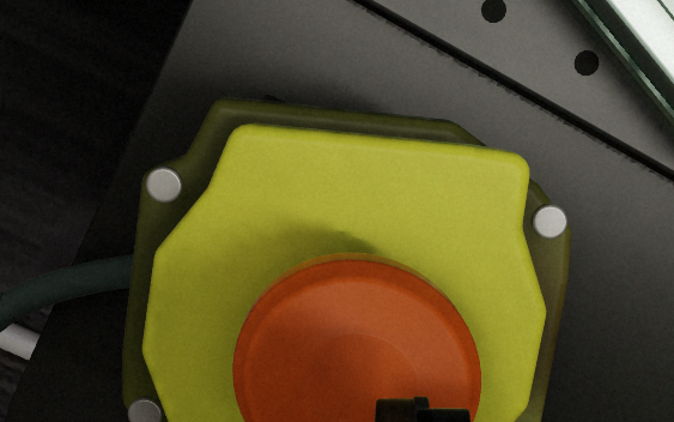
**Question:** Does the stop button at column 265, row 269 or the point at column 77, row 371 sit farther from the camera?
**Answer:** the point at column 77, row 371

**Question:** Which has more distance from the camera: the point at column 125, row 375 or the point at column 268, row 377?
**Answer:** the point at column 125, row 375

**Question:** How far from the camera would you say the point at column 545, row 24 is in cm?
**Answer:** about 22.8 cm

